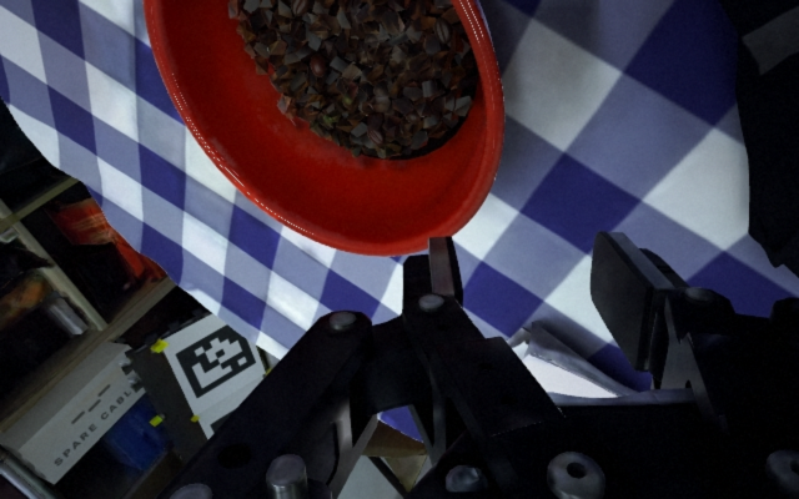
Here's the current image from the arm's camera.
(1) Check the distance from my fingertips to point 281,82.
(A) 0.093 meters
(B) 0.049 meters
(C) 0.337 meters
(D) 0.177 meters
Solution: (D) 0.177 meters
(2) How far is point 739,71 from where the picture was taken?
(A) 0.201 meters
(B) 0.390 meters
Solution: (A) 0.201 meters
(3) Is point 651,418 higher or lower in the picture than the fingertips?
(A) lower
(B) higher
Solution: (A) lower
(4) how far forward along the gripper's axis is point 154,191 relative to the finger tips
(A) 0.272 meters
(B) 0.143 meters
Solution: (A) 0.272 meters
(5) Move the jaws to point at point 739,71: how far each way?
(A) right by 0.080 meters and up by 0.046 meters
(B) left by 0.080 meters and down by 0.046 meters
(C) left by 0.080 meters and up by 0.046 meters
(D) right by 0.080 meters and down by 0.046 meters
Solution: (A) right by 0.080 meters and up by 0.046 meters
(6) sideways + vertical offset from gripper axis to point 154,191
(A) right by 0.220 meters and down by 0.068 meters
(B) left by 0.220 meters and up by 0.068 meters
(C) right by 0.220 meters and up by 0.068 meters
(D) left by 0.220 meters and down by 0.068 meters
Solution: (D) left by 0.220 meters and down by 0.068 meters
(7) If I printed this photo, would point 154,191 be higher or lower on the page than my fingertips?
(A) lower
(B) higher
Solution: (B) higher
